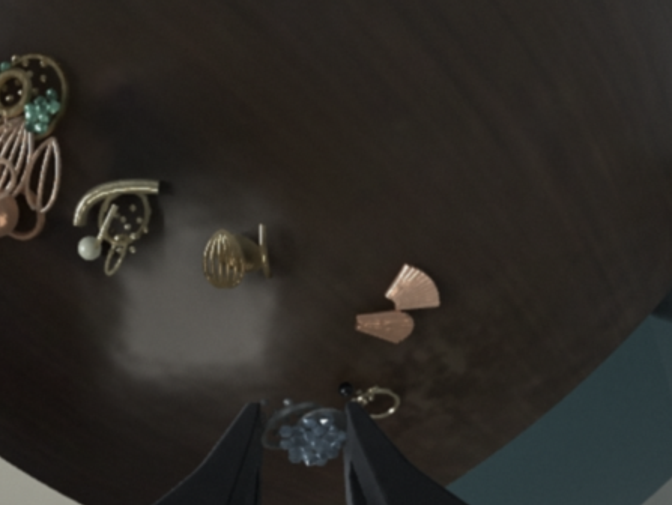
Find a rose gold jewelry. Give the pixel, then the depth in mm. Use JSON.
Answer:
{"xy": [2, 220], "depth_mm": 108}

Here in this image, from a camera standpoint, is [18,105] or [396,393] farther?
[396,393]

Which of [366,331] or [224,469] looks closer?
[224,469]

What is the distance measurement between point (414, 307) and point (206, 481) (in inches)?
4.30

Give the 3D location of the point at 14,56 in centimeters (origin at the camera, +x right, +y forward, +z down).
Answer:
(-9.4, 9.4, -5.6)

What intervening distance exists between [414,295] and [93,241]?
110mm

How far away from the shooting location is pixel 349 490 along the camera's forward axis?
0.092m

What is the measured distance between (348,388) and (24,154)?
0.468 feet

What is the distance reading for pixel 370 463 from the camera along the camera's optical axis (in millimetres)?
72

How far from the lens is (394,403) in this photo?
0.602 feet

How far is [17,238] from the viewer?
11.8 cm

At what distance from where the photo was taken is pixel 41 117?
9.9 centimetres

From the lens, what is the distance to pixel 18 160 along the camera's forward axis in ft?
0.345

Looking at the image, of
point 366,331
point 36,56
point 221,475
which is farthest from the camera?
point 366,331

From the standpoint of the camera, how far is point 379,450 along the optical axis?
3.03 inches

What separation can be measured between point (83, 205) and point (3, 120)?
3.9 centimetres

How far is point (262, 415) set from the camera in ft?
0.331

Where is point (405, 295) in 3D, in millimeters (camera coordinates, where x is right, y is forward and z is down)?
(25, 155, 15)

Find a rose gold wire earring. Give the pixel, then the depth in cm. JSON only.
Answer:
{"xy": [17, 127], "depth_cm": 10.2}

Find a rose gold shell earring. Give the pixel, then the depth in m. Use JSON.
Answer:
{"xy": [400, 328], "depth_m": 0.161}
